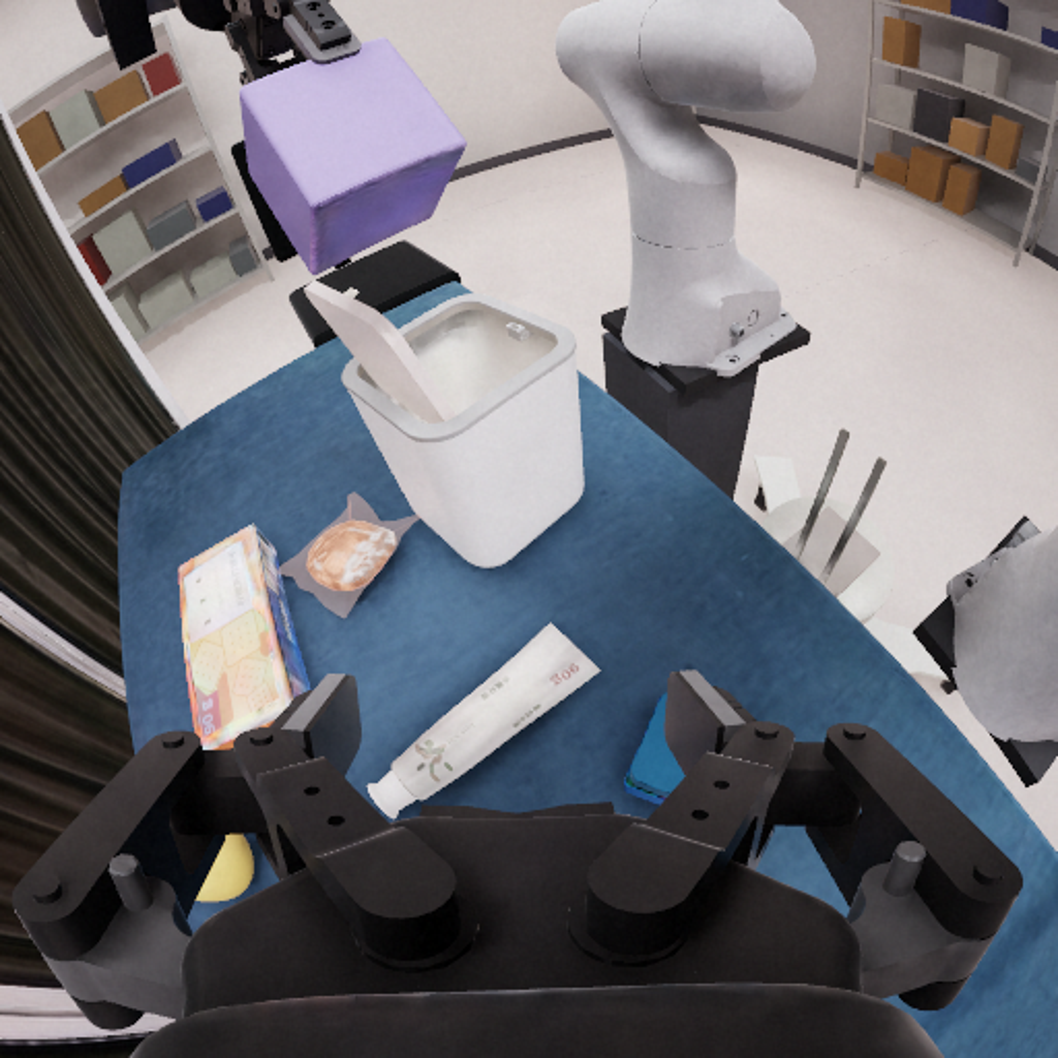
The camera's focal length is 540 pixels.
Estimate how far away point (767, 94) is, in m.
0.291
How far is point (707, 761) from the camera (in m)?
0.080
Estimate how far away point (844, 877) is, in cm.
7.4
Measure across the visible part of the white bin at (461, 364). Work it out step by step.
Real size ≈ 16.3 cm
Edges: (376, 439), (573, 332)
Size in the image = √((573 - 376)² + (439 - 332)²) = 224 px
